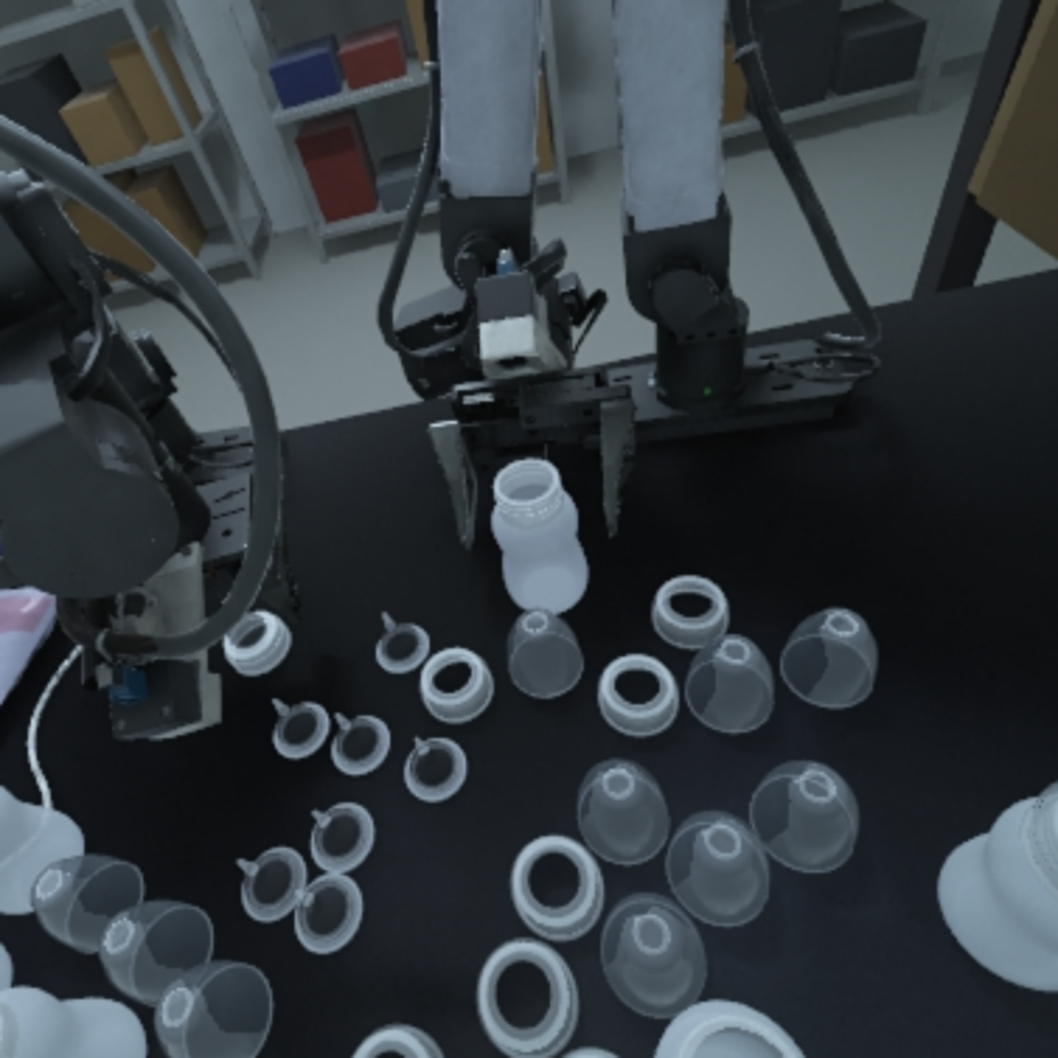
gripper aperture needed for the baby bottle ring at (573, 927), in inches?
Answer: 1.6 inches.
